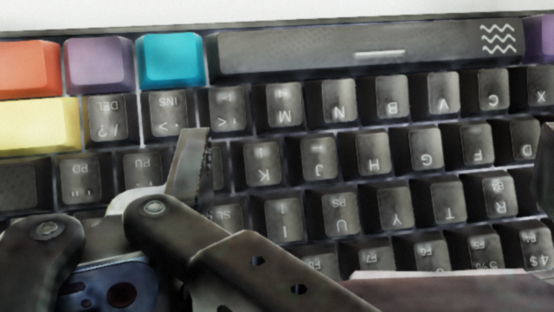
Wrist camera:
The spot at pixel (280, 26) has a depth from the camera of 0.219 m.
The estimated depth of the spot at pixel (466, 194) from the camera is 0.212 m.
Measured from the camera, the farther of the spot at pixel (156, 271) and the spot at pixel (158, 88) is the spot at pixel (158, 88).
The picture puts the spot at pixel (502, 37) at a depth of 0.216 m.
